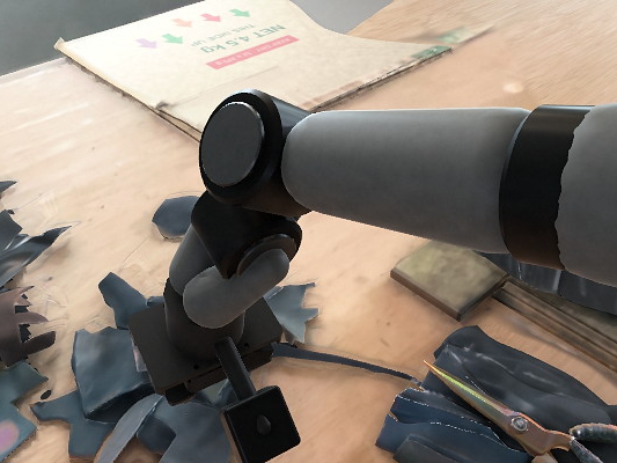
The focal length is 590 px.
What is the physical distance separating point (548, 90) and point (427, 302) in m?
0.600

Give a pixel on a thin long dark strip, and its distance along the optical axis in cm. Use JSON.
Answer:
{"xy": [294, 352], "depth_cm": 59.4}

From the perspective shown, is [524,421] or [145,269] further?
[145,269]

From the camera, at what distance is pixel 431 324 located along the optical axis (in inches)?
25.11

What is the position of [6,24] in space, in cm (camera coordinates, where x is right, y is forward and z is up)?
(-106.0, 203.9, 72.5)

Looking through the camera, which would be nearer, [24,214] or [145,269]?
[145,269]

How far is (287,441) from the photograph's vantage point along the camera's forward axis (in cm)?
38.8

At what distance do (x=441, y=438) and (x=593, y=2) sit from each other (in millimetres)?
1296

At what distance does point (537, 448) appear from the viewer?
0.482m

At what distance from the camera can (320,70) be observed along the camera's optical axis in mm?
1096

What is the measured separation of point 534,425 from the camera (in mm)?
495

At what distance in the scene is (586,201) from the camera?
0.200 m

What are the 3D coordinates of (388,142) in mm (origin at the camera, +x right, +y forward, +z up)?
(34, 256, 38)

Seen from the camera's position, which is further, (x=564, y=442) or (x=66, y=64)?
(x=66, y=64)

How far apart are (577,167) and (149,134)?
80.9 centimetres

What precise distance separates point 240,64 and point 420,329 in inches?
26.78

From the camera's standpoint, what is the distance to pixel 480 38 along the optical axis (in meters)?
1.247

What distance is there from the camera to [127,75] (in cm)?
106.3
